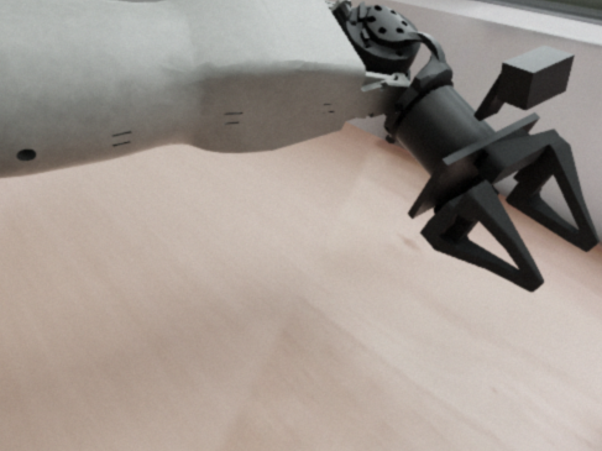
Which is the closer of the two, the point at (84, 132) or the point at (357, 59)? Use a full sentence. Looking at the point at (84, 132) and the point at (357, 59), the camera sits closer to the point at (84, 132).
Tell me the distance from the viewpoint to the point at (263, 62). (in inches) No need to be exact. Use a full sentence. The point at (263, 62) has a depth from the camera of 15 in.
Check: the point at (153, 131) nearer than 20 in to camera? Yep.
Of the point at (74, 31) and the point at (245, 142), which is a longer way from the camera? Use a full sentence. Checking the point at (74, 31) against the point at (245, 142), the farther from the camera turns out to be the point at (245, 142).
What's the range from the camera to the point at (464, 210), in inches? No need to be exact. Use a full sentence. The distance from the camera to the point at (464, 210) is 15 in.
